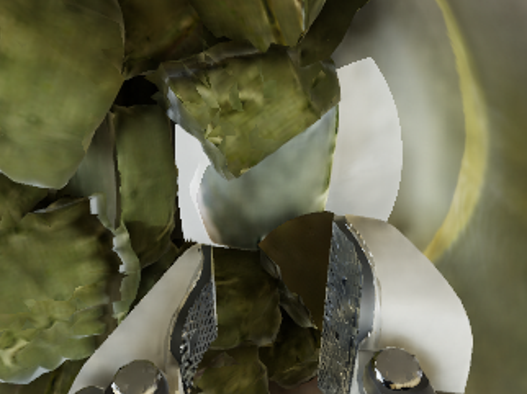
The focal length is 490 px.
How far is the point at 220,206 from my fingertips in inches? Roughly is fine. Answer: 2 in
